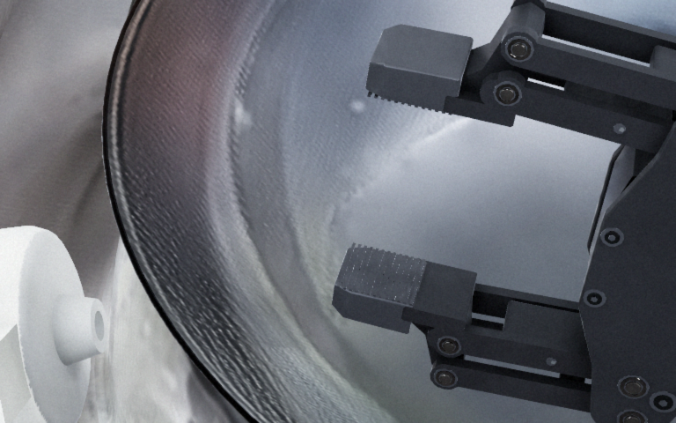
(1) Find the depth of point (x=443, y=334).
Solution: 32.4 cm
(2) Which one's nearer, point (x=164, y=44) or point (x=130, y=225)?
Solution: point (x=130, y=225)
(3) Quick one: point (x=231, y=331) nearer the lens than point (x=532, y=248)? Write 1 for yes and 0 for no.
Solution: 1
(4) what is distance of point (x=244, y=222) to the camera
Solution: 59.3 cm
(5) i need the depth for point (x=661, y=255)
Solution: 29.3 cm
